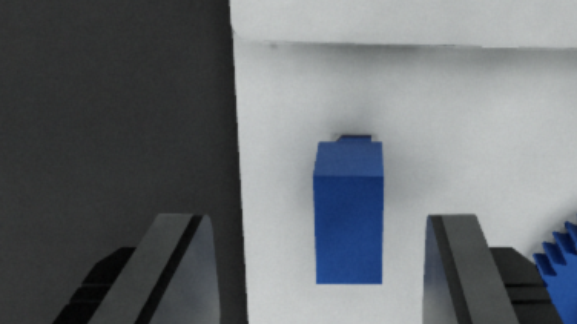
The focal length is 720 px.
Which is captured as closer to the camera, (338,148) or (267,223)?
(338,148)

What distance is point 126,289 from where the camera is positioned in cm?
8.6

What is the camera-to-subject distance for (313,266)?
0.158 metres

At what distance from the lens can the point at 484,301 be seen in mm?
79

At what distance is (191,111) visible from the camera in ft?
0.508

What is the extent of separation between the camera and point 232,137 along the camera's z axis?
0.512ft

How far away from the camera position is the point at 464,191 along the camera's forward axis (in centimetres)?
14.8

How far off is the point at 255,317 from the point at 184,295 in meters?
0.073

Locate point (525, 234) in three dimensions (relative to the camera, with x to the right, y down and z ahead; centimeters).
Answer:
(5.1, 1.5, 15.0)

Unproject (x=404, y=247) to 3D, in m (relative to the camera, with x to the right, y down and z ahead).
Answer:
(0.025, 0.019, 0.154)

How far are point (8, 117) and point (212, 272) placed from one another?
0.240 ft

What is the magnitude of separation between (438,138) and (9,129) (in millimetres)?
90

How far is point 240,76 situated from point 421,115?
0.036 metres

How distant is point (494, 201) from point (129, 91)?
0.079 m

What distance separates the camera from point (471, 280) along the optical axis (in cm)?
8.4

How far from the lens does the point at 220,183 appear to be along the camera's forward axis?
0.160 meters

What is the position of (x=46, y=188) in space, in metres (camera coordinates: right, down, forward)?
(-0.053, 0.006, 0.165)

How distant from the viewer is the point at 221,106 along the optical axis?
15.4 cm

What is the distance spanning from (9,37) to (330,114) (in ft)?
0.216
